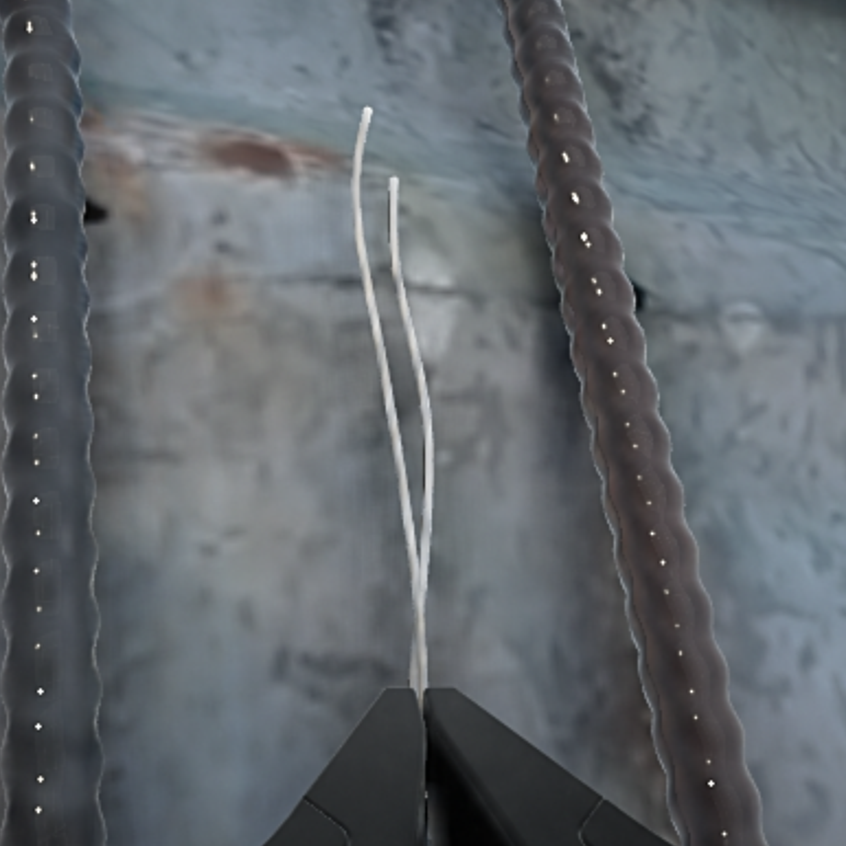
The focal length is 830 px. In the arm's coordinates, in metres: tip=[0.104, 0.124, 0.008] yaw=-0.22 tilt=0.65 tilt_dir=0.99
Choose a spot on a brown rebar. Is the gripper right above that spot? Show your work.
Brown rebar: at (645, 540)
Spot straight below the gripper: (375, 733)
Error right in the picture ≈ 0.033 m
Error up in the picture ≈ 0.026 m
Picture right, in the arm's axes = (cos(yaw), sin(yaw)) = (cos(-0.22), sin(-0.22)) = (0.976, -0.218)
Picture up, in the arm's axes = (-sin(yaw), cos(yaw)) = (0.218, 0.976)
Move = error right × picture right + error up × picture up = 0.033 × (0.976, -0.218) + 0.026 × (0.218, 0.976) = (0.038, 0.018) m
New position = tip + move = (0.104, 0.124) + (0.038, 0.018) = (0.142, 0.142) m
Distance to move = √(0.038² + 0.018²) = 0.042 m
Lined up (within 0.02 m)? 0.042 ≥ 0.02, so no
